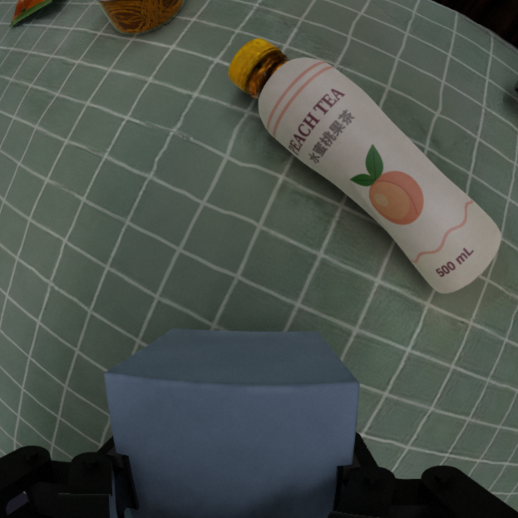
To center the white drink bottle at pixel (308,130) on the tool axis, the gripper moves 3.4cm right and 14.7cm up.
The left/right displacement of the clear round jar at pixel (153,13) relative to the tool tip is 9.3cm left.
Counting only the direction the gripper points, the white drink bottle at pixel (308,130) is ahead of the jaw tips by 5.8cm.
Aligning the fingers with the clear round jar at pixel (153,13), as seen in the wrist camera, takes a vertical move of 29.0cm up.
The distance from the camera to the clear round jar at pixel (153,13) is 22.2cm.
